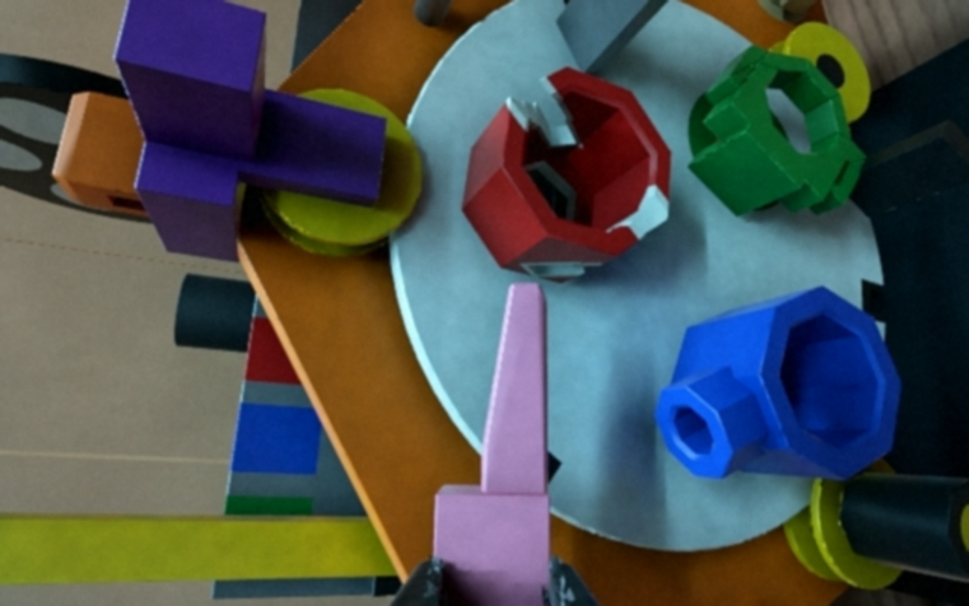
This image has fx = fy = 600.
Along where the gripper points, the separation between its tips and the purple branching block at (342, 182) is 5.0 cm.
To line the gripper up with the yellow bar at (94, 546), it needs to move 8.1 cm to the left.
The side offset from the fingertips to the black octagonal cylinder at (897, 535) works out to 9.2 cm to the right.
You point straight at the purple branching block at (342, 182) after moving 3.0 cm to the left and 5.1 cm up.
The along-axis distance from the fingertips to the yellow bar at (94, 546) works out to 2.9 cm.
